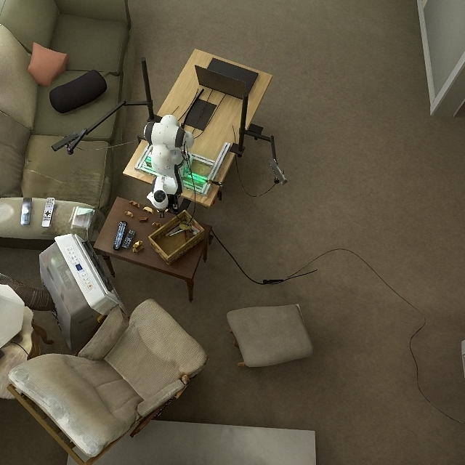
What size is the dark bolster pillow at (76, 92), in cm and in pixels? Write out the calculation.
Actual size ~ 42.6 cm
Opposite edges: (51, 105), (104, 79)
Apparent size = sqrt((104 - 51)**2 + (105 - 79)**2) = 59 px
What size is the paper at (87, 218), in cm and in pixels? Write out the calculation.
Actual size ~ 14.9 cm
Opposite edges: (74, 215), (97, 220)
Apparent size = sqrt((97 - 74)**2 + (220 - 215)**2) = 24 px
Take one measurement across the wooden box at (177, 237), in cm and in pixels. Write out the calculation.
Actual size ~ 21.7 cm
Opposite edges: (166, 223), (187, 250)
Apparent size = sqrt((187 - 166)**2 + (250 - 223)**2) = 34 px
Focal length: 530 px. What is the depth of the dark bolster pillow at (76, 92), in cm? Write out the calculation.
Distance from the camera = focal length * actual size / apparent size = 530 * 42.6 / 59 = 382.7 cm
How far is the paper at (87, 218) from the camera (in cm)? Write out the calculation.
Distance from the camera = focal length * actual size / apparent size = 530 * 14.9 / 24 = 329.0 cm
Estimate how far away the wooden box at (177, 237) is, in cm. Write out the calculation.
Distance from the camera = focal length * actual size / apparent size = 530 * 21.7 / 34 = 338.3 cm
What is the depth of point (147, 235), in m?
3.397
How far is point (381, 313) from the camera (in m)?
3.860
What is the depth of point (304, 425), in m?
3.506
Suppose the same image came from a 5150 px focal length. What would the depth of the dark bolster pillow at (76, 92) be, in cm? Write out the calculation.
Distance from the camera = focal length * actual size / apparent size = 5150 * 42.6 / 59 = 3718.5 cm
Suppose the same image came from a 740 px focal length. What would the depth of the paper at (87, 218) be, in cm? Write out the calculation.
Distance from the camera = focal length * actual size / apparent size = 740 * 14.9 / 24 = 459.4 cm
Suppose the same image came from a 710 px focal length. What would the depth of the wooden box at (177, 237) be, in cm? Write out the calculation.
Distance from the camera = focal length * actual size / apparent size = 710 * 21.7 / 34 = 453.1 cm
